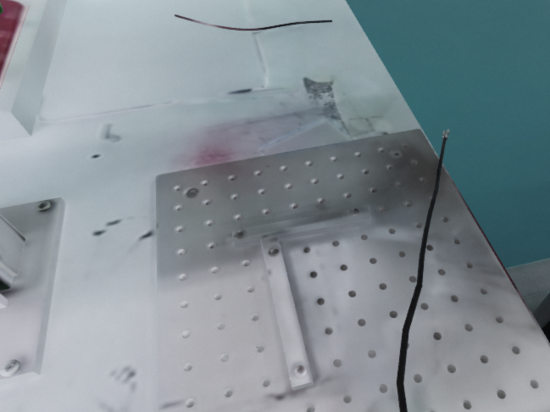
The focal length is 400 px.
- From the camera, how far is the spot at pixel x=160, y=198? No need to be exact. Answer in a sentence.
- The estimated depth of the spot at pixel x=160, y=198 from the camera is 39 centimetres.
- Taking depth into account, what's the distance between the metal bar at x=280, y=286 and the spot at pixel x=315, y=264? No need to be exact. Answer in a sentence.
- Measured in 3D, the distance from the metal bar at x=280, y=286 to the spot at pixel x=315, y=264 is 4 centimetres.
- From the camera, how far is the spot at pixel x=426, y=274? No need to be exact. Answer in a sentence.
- From the viewpoint of this photo, the spot at pixel x=426, y=274 is 30 centimetres away.
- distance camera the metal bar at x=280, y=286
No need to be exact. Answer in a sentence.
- The distance between the lens and the metal bar at x=280, y=286 is 30 centimetres.
